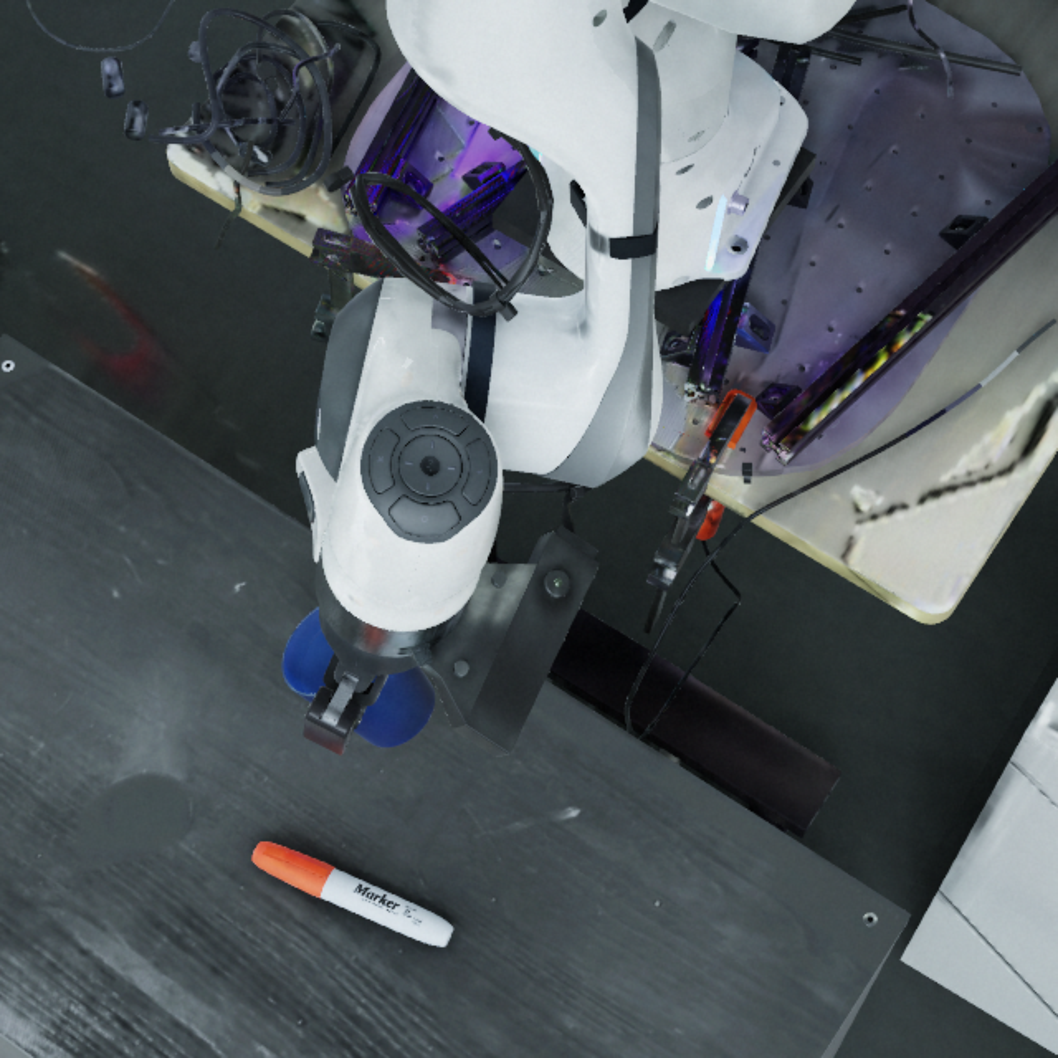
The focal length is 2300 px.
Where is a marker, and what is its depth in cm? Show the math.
Location: (346, 890)
Opposite edges: (326, 882), (449, 937)
Span in the image = √((449 - 326)² + (937 - 882)²) = 135 px
Actual span ≈ 8.6 cm
Depth = focal length · actual span / span in the image = 2300 · 8.6 / 135 = 146.5 cm
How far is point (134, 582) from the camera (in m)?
1.572
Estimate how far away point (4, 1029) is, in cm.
143.4
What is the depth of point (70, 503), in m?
1.599
